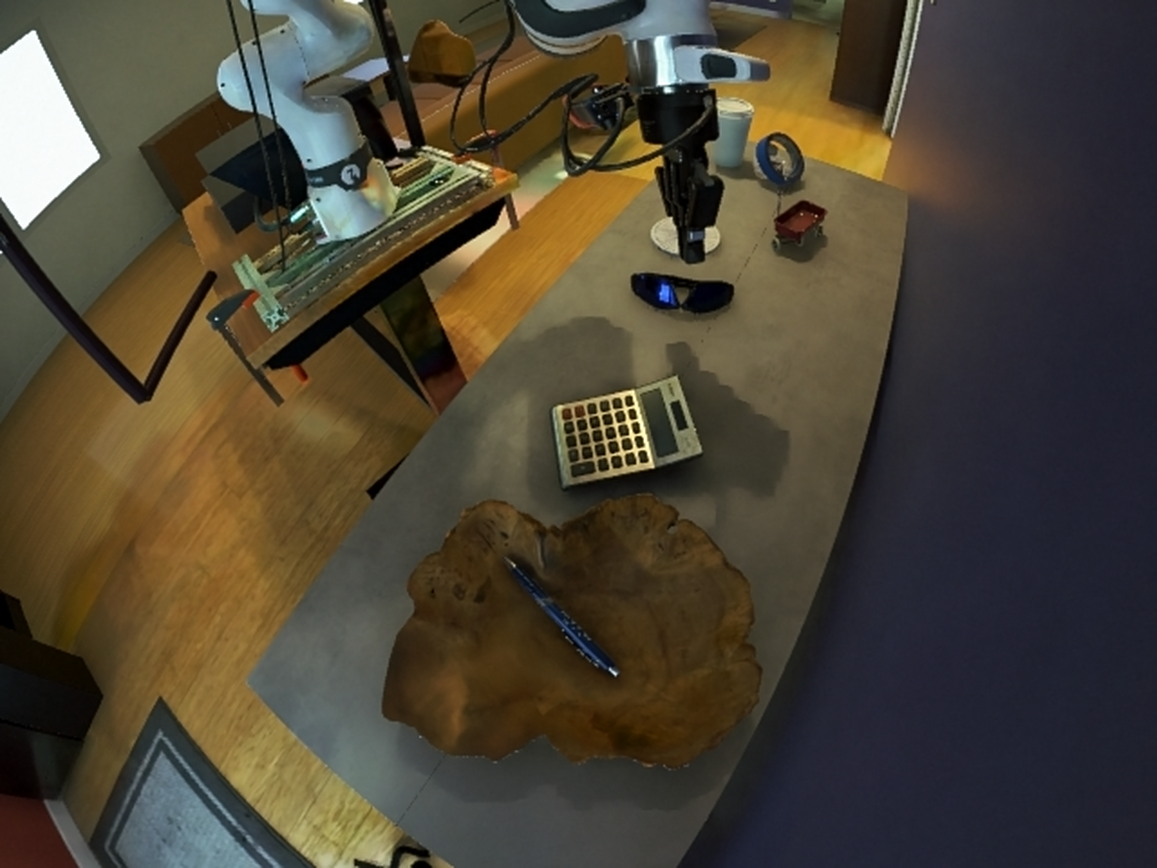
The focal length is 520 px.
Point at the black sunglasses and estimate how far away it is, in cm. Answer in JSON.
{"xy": [651, 292], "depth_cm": 62.9}
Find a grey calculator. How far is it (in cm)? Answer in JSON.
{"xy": [628, 418], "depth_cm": 53.6}
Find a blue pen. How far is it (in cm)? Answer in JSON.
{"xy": [590, 653], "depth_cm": 40.5}
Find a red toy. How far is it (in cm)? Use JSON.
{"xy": [803, 219], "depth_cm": 69.4}
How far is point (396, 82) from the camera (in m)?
0.853
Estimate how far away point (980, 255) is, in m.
0.308
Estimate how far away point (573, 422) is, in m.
0.544
